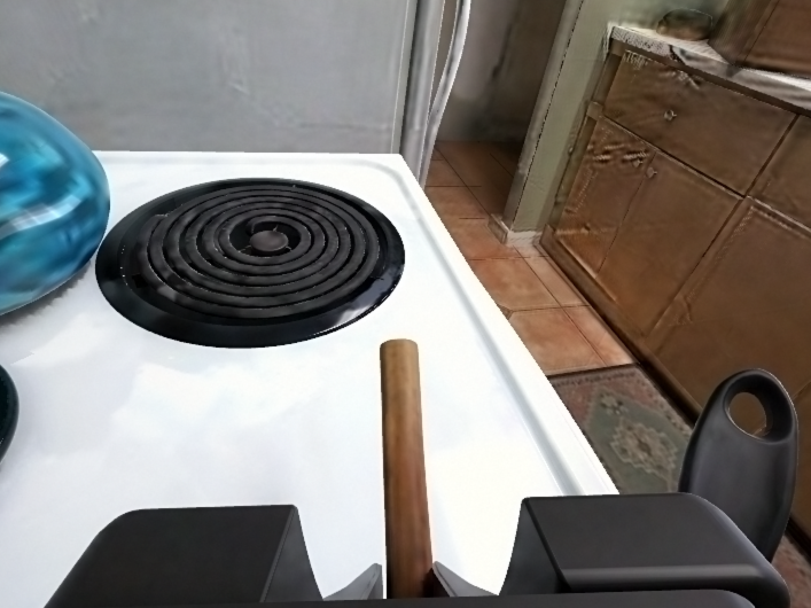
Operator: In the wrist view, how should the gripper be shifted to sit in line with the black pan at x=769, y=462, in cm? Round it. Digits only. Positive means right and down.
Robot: (13, -2)
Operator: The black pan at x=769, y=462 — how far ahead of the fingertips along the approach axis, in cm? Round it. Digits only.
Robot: 3
